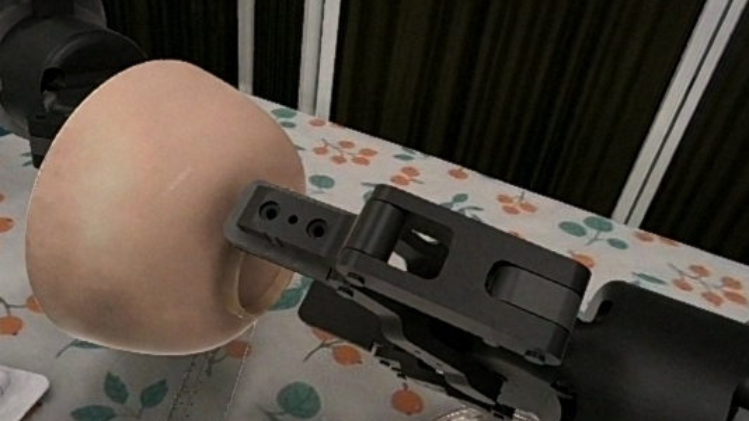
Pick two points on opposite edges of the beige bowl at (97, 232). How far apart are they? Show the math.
Actual span ≈ 10.7 cm
Edges: (142, 353), (189, 63)
Apparent span = √((189 - 142)² + (353 - 63)²) = 294 px
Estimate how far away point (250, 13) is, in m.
1.304
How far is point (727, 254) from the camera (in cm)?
94.1
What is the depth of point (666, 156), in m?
0.907
